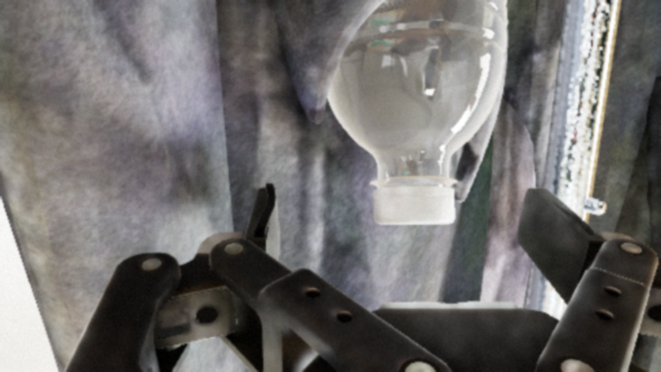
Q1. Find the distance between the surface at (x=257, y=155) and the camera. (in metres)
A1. Roughly 0.164 m.

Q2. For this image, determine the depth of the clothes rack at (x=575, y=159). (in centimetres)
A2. It's about 22.8 cm away.

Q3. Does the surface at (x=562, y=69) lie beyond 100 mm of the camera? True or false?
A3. True

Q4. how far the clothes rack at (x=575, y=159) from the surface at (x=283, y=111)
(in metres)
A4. Just about 0.154 m.

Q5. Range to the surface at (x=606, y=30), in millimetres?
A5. Somewhere near 214 mm.

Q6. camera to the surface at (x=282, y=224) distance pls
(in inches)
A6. 6.9 in, roughly.

